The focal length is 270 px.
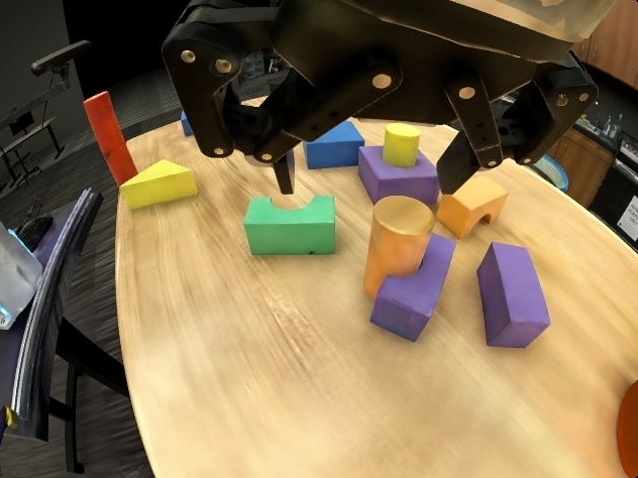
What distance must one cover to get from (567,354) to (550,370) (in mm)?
29

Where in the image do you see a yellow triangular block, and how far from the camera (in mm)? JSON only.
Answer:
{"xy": [157, 176], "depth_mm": 286}

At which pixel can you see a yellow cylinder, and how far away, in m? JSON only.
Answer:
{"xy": [401, 147], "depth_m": 0.261}

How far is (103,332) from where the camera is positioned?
116.0 cm

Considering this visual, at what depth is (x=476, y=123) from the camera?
75mm

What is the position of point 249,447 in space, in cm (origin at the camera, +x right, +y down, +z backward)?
(-4.2, 12.6, -12.9)

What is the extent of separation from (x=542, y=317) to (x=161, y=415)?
27.1cm

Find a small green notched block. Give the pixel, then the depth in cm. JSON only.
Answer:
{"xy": [300, 239], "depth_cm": 22.9}

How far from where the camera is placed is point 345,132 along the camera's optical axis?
348 mm

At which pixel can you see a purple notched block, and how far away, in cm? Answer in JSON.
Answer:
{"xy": [404, 320], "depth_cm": 16.8}

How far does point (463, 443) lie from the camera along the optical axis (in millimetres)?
122

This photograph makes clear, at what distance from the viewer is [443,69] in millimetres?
62

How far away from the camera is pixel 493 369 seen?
0.156 metres

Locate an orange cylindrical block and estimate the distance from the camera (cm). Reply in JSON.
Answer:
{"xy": [408, 233], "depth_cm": 15.1}

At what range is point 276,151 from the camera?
101 millimetres

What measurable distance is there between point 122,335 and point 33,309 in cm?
32.4

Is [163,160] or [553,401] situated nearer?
[553,401]

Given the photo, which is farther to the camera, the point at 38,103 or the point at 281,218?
the point at 38,103

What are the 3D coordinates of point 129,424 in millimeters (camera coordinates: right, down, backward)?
(-857, 841, -834)

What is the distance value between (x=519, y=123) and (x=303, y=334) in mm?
186

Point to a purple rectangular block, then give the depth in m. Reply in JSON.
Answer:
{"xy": [504, 311], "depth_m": 0.155}

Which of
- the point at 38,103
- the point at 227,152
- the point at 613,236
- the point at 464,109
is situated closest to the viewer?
the point at 464,109

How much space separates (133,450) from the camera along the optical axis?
2.456ft
